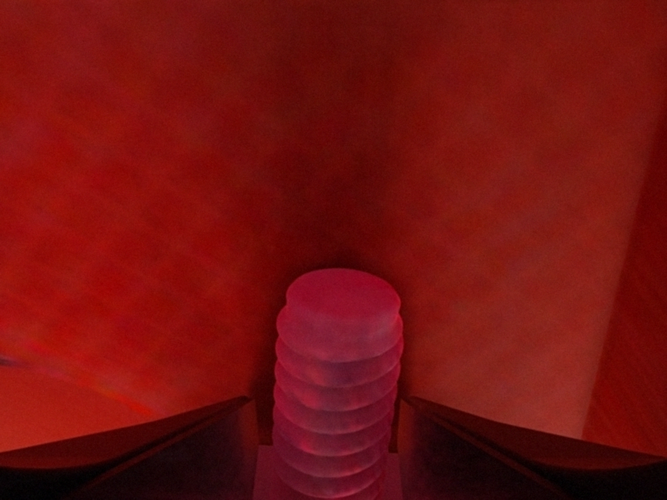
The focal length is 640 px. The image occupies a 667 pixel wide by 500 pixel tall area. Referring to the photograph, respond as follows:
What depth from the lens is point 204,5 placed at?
7.1cm

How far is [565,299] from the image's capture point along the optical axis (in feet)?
0.32

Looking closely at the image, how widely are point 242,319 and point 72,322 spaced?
27 millimetres

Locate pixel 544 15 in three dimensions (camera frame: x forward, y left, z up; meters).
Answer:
(0.071, -0.024, 0.026)

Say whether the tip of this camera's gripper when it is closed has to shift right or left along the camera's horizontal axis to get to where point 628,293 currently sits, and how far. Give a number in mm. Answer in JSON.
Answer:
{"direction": "right", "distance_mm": 44}

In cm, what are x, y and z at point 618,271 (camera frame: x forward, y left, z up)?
(9.3, -4.2, -0.3)

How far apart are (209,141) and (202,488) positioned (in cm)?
4.2

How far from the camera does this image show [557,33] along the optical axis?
0.238 ft

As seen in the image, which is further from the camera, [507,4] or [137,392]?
[137,392]

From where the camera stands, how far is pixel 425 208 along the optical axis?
0.286 ft

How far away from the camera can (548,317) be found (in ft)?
0.32

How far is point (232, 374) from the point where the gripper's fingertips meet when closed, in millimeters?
18

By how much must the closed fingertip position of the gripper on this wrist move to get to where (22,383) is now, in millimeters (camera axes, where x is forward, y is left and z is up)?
(1, 53, 6)

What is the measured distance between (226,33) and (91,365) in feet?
0.21

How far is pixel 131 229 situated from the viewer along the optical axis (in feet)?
0.30

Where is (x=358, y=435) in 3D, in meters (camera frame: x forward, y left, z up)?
(0.086, -0.003, -0.025)

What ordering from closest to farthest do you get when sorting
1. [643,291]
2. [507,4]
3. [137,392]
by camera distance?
1. [507,4]
2. [643,291]
3. [137,392]

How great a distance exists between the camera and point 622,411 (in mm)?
104

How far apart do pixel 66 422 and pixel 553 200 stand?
93 millimetres

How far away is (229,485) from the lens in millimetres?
84

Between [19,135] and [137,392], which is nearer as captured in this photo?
[19,135]

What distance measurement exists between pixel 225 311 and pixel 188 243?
1.4cm

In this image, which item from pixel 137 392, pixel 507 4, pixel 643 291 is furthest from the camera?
pixel 137 392

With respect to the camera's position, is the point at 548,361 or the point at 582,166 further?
the point at 548,361

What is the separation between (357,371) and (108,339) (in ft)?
0.15

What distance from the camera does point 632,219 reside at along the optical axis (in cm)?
8.7
